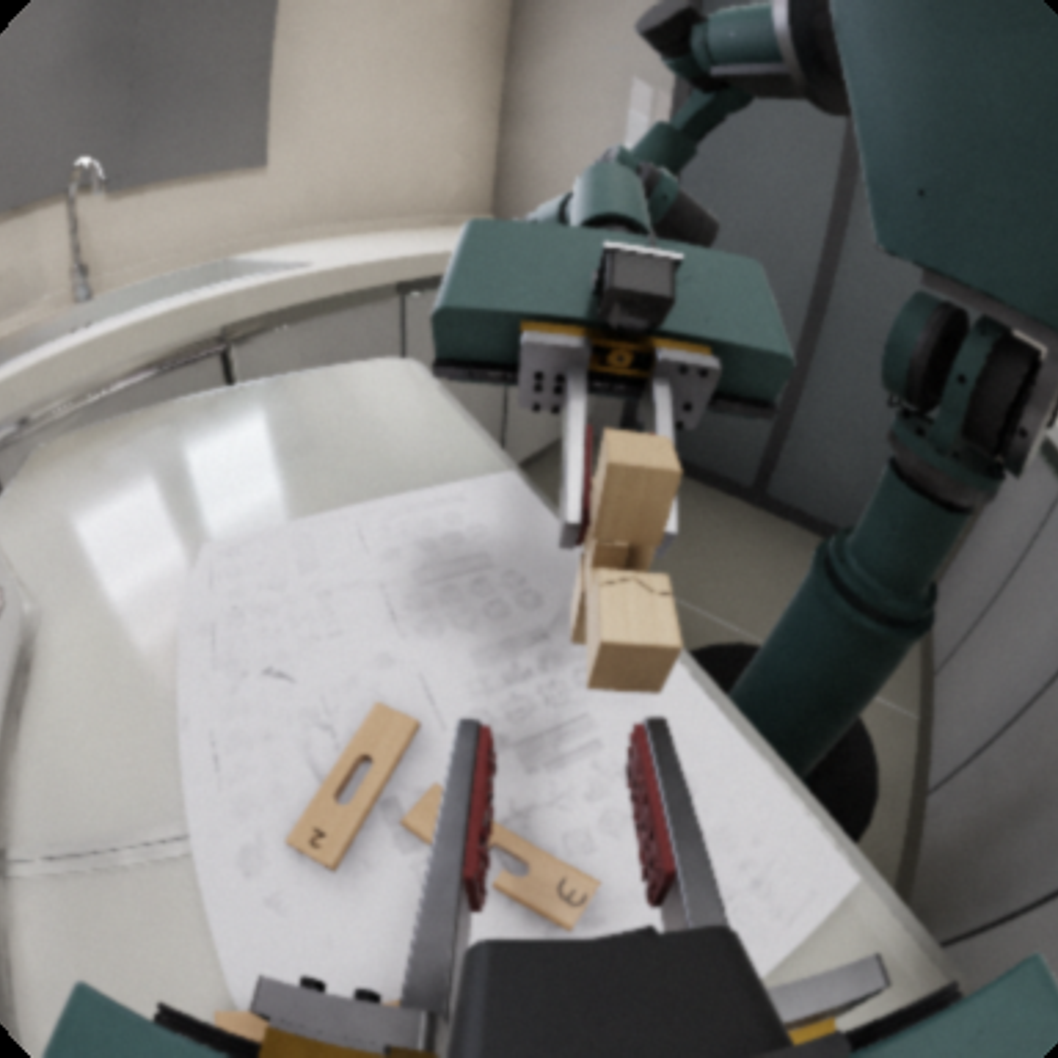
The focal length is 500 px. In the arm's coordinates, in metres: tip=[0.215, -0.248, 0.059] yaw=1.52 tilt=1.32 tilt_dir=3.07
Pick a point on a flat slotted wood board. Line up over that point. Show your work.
Flat slotted wood board: pixel (337, 827)
Spot straight below the gripper: (522, 874)
Gap right in the image ≈ -0.087 m
Gap up in the image ≈ 0.012 m
Image right, in the arm's axes = (cos(yaw), sin(yaw)) = (cos(1.52), sin(1.52)) = (0.051, 0.999)
Image up, in the arm's axes = (-sin(yaw), cos(yaw)) = (-0.999, 0.051)
Move = gap right × image right + gap up × image up = -0.087 × (0.051, 0.999) + 0.012 × (-0.999, 0.051) = (-0.016, -0.086) m
Goal = tip + move = (0.215, -0.248) + (-0.016, -0.086) = (0.199, -0.334) m
Distance to move = √((-0.016)² + (-0.086)²) = 0.087 m
Lined up before the move (within 0.02 m)? 0.087 ≥ 0.02, so no
